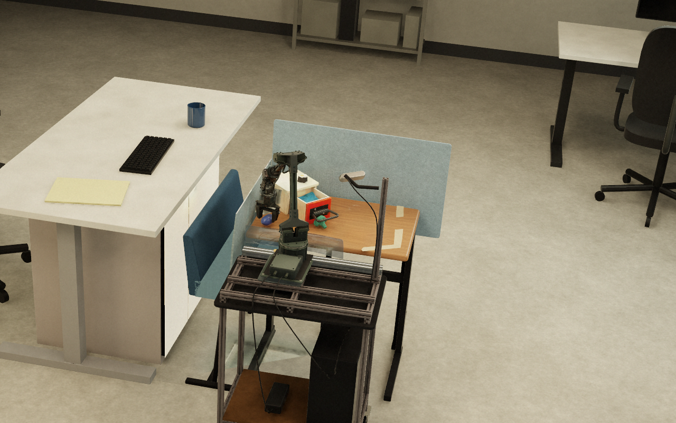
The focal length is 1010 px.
Q1. In this picture, how far from the camera is point (49, 403)? Report lengths in feet.
A1. 12.6

Q2. From the computer keyboard at pixel (147, 165), how far is point (378, 283)? Report lengths in feet.
A2. 3.8

Q3. Along the viewing direction, how far away is the computer keyboard at pixel (147, 165)? Report lengths in feet.
A3. 13.3

Q4. Is the desk mug at pixel (196, 121) nearer than 23 ft to the camera or not?
A4. yes

Q5. More than 12 ft between the camera and point (167, 112)?
A5. yes

